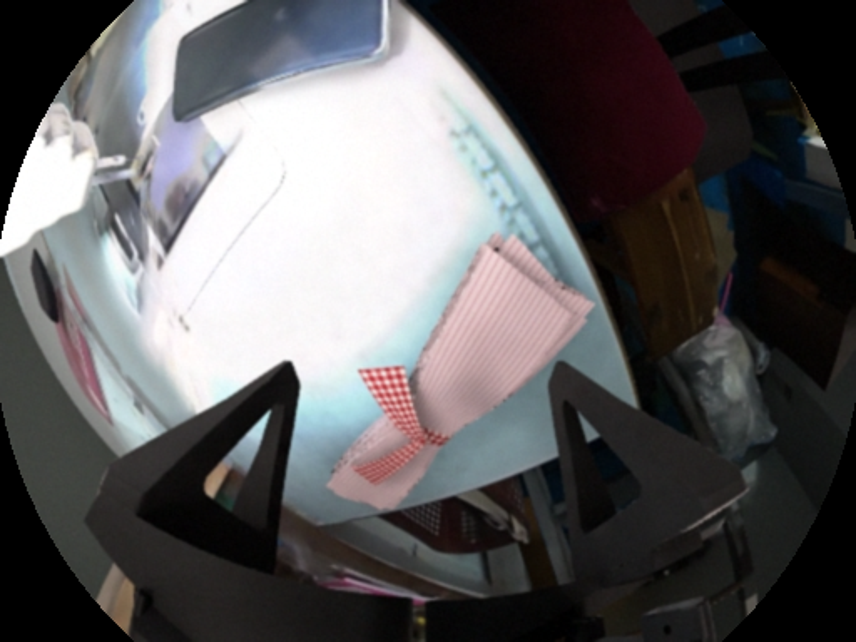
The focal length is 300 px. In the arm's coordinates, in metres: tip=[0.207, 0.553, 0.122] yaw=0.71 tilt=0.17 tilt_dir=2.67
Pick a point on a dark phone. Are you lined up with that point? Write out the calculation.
Dark phone: pixel (306, 44)
Going straight down, the gripper lands at: (434, 291)
Gap right in the picture ≈ -0.070 m
Gap up in the picture ≈ 0.155 m
Picture right, in the arm's axes = (cos(yaw), sin(yaw)) = (cos(0.71), sin(0.71)) = (0.758, 0.652)
Picture up, in the arm's axes = (-sin(yaw), cos(yaw)) = (-0.652, 0.758)
Move = gap right × picture right + gap up × picture up = -0.070 × (0.758, 0.652) + 0.155 × (-0.652, 0.758) = (-0.154, 0.072) m
Goal = tip + move = (0.207, 0.553) + (-0.154, 0.072) = (0.053, 0.625) m
Distance to move = √((-0.154)² + 0.072²) = 0.170 m
Lined up (within 0.02 m)? 0.170 ≥ 0.02, so no
